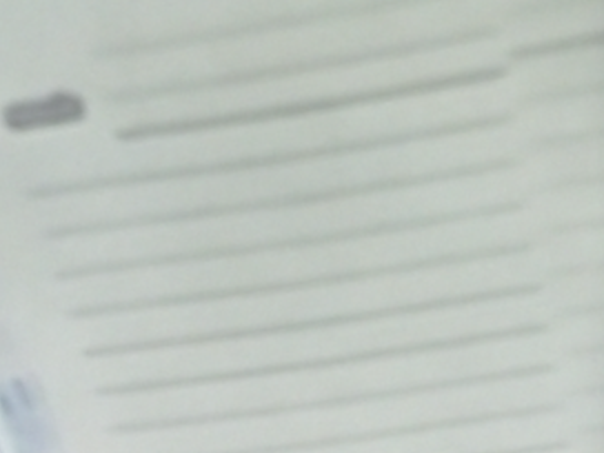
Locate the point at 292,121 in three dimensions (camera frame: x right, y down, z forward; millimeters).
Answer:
(-1, -12, 194)

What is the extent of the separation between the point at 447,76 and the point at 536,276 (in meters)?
0.029

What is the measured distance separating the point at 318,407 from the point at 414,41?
0.052 m

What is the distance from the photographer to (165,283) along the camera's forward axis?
0.676 feet

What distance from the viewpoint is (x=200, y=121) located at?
7.65 inches

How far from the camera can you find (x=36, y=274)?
0.677ft

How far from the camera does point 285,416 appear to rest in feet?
0.704

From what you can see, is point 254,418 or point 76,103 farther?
point 254,418

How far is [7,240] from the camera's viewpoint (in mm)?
204

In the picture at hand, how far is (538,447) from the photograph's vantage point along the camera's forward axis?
0.705 feet

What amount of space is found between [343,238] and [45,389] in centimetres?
4.5

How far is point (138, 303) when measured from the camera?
0.682 feet

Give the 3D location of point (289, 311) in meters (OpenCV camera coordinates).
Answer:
(-0.002, 0.011, 0.207)

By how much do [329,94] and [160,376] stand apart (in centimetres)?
4.6

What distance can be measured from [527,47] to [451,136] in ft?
0.046

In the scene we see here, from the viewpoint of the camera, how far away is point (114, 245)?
0.204 meters

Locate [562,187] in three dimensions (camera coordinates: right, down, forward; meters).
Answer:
(0.031, -0.005, 0.197)

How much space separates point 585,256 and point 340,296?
3.0 centimetres

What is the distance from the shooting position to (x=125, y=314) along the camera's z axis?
0.685 ft
